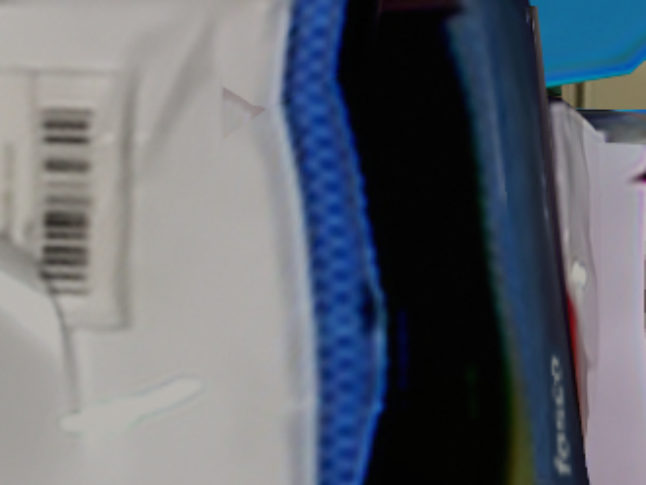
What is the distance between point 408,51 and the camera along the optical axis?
541 mm

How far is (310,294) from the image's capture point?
53.7 centimetres

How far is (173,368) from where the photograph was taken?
544 millimetres

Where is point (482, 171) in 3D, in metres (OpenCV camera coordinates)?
(0.040, -0.018, 0.530)

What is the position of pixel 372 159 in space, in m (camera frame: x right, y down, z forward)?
(0.013, -0.021, 0.538)

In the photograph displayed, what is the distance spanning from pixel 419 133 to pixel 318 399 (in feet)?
0.237

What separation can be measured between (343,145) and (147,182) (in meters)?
0.053

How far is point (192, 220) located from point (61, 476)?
0.076 m

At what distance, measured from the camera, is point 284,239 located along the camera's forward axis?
541mm

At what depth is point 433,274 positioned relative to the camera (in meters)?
0.530

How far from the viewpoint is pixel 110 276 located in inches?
21.69

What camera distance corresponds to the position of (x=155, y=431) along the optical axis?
54.5cm

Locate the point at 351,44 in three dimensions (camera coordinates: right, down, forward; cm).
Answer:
(0.7, -5.1, 54.4)

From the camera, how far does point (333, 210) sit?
0.538 m

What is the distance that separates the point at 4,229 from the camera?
0.555 metres
